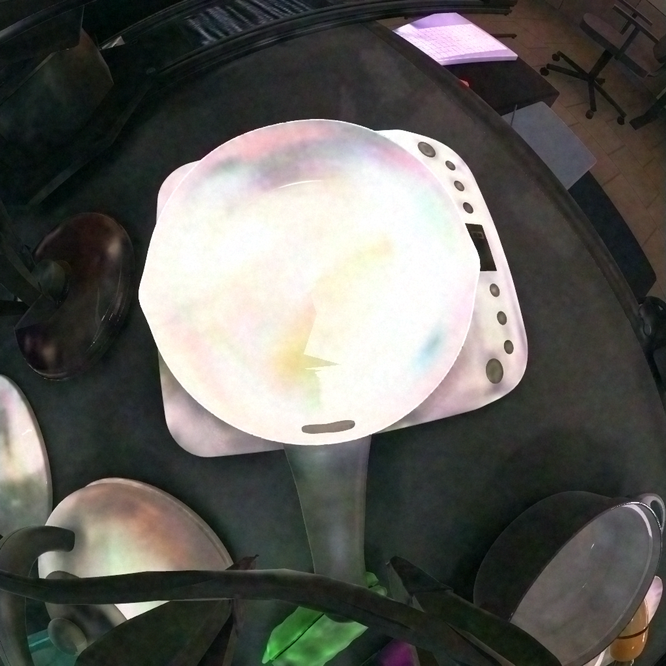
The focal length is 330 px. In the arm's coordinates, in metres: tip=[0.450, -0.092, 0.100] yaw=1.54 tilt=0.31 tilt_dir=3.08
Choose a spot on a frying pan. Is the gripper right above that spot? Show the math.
Frying pan: at (255, 256)
Going straight down, the gripper lands at: (322, 554)
Gap right in the picture ≈ -0.029 m
Gap up in the picture ≈ 0.122 m
Picture right, in the arm's axes = (cos(yaw), sin(yaw)) = (cos(1.54), sin(1.54)) = (0.031, 1.000)
Picture up, in the arm's axes = (-sin(yaw), cos(yaw)) = (-1.000, 0.031)
Move = gap right × picture right + gap up × picture up = -0.029 × (0.031, 1.000) + 0.122 × (-1.000, 0.031) = (-0.123, -0.025) m
Goal = tip + move = (0.450, -0.092) + (-0.123, -0.025) = (0.327, -0.117) m
Length of the move = √((-0.123)² + (-0.025)²) = 0.126 m
Lined up (within 0.02 m)? 0.126 ≥ 0.02, so no
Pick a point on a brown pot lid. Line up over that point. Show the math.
Brown pot lid: at (62, 346)
Going straight down, the gripper lands at: (322, 554)
Gap right in the picture ≈ -0.153 m
Gap up in the picture ≈ 0.085 m
Picture right, in the arm's axes = (cos(yaw), sin(yaw)) = (cos(1.54), sin(1.54)) = (0.031, 1.000)
Picture up, in the arm's axes = (-sin(yaw), cos(yaw)) = (-1.000, 0.031)
Move = gap right × picture right + gap up × picture up = -0.153 × (0.031, 1.000) + 0.085 × (-1.000, 0.031) = (-0.090, -0.150) m
Goal = tip + move = (0.450, -0.092) + (-0.090, -0.150) = (0.360, -0.242) m
Length of the move = √((-0.090)² + (-0.150)²) = 0.175 m
Lined up already (within 0.02 m)? 0.175 ≥ 0.02, so no
